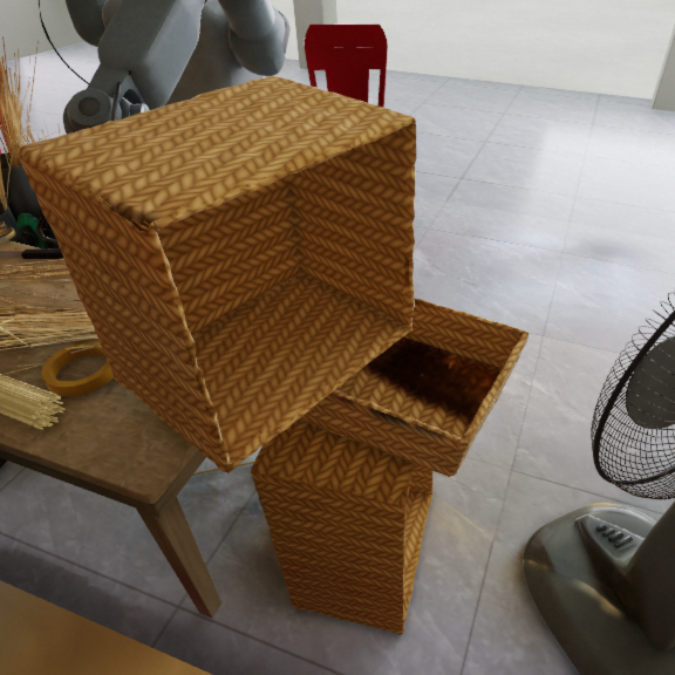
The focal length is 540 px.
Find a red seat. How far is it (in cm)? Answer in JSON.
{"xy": [349, 72], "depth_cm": 212.7}
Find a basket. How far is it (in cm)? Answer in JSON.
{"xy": [184, 216], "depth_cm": 43.0}
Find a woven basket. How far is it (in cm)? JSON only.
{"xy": [338, 533], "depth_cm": 77.6}
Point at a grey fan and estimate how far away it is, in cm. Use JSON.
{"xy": [606, 565], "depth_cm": 94.2}
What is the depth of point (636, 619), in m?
0.900
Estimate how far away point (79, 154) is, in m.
0.508
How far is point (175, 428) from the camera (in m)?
0.646
